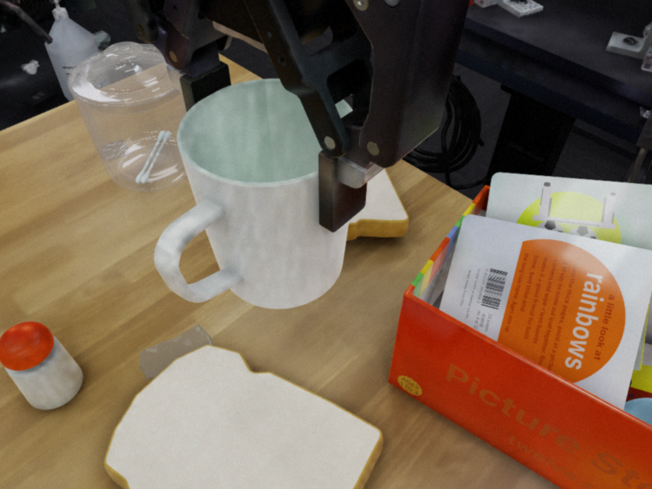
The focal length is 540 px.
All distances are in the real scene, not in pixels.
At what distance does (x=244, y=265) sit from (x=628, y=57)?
0.51 meters

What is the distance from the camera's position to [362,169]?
7.22 inches

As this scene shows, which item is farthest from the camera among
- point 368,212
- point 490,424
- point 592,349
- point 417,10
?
point 368,212

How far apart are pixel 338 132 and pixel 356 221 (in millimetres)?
233

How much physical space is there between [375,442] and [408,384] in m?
0.05

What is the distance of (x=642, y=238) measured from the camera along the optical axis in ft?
0.95

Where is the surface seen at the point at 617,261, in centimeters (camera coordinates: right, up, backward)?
(15.2, -0.9, -28.1)

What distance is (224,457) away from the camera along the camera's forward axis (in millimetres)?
297

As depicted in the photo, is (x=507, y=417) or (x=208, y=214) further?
(x=507, y=417)

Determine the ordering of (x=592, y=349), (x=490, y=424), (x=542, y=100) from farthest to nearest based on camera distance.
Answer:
1. (x=542, y=100)
2. (x=490, y=424)
3. (x=592, y=349)

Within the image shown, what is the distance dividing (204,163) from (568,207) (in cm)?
20.3

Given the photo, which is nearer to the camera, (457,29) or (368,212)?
(457,29)

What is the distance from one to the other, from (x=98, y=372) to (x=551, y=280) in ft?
0.94

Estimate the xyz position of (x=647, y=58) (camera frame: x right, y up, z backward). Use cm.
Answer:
(31.3, 18.1, -52.3)

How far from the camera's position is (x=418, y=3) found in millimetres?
128

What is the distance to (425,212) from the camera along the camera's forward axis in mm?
456

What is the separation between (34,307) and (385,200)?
27.1 cm

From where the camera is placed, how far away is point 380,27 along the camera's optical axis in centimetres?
13.9

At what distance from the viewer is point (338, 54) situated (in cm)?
17.2

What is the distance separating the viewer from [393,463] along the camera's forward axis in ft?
1.04

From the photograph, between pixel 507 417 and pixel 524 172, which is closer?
pixel 507 417

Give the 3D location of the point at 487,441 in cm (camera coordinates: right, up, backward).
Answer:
(9.6, -11.7, -32.1)

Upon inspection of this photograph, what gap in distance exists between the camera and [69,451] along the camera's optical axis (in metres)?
0.32
